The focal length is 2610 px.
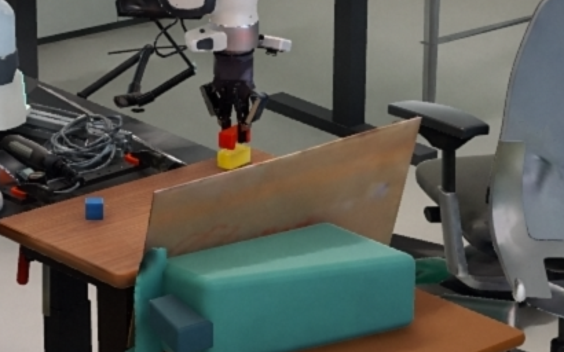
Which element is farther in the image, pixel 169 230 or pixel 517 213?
pixel 517 213

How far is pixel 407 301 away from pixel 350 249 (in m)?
0.13

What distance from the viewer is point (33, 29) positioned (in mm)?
6424

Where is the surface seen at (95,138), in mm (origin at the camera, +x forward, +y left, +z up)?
(4923, 349, 71)

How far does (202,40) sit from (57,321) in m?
0.63

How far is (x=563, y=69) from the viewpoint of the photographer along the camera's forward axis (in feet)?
16.00

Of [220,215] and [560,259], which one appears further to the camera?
[560,259]

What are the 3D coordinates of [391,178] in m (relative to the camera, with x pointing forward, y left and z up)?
(4.621, -0.193, -0.004)

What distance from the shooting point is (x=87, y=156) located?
488.8 centimetres

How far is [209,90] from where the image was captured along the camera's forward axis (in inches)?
187.73

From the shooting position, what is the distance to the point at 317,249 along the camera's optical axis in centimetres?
439.6

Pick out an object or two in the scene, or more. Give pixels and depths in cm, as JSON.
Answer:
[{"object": "thin upright board", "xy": [355, 182], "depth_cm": 455.4}, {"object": "teal box", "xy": [215, 292], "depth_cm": 421.4}]

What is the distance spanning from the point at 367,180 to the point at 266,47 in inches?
13.93

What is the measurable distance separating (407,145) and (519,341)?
0.42 meters

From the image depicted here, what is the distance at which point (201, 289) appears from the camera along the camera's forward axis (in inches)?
165.95

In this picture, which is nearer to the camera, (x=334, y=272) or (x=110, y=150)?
(x=334, y=272)

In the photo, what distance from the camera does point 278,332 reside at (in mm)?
4301

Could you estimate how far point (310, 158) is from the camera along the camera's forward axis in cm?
443.6
